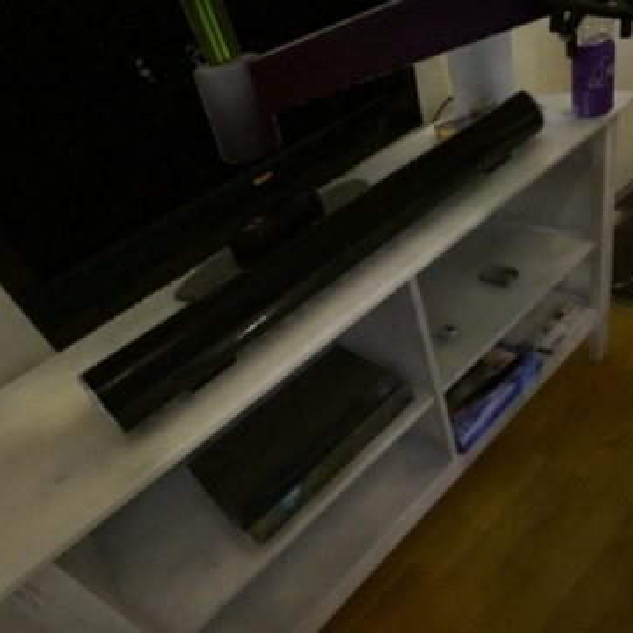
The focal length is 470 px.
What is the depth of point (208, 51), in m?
0.194
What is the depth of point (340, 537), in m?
0.882
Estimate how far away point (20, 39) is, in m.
0.517
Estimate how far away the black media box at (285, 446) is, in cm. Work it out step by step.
Actual size ≈ 35.3 cm
Edge pixels: (219, 509), (374, 363)
Size in the image = √((374 − 219)² + (509 − 363)²) = 213 px
Distance from the camera = focal length × actual size ÷ size in the image = 470 × 35.3 ÷ 213 = 77.9 cm
